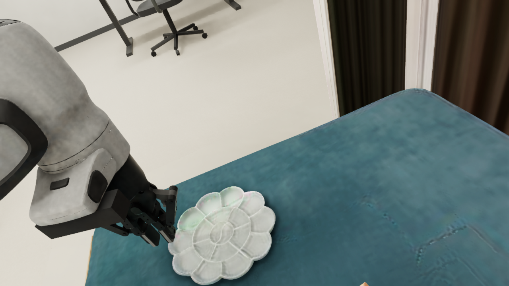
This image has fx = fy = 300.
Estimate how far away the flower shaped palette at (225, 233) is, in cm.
45.9
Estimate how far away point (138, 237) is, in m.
0.533
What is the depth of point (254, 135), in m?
1.748
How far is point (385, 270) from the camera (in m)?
0.374
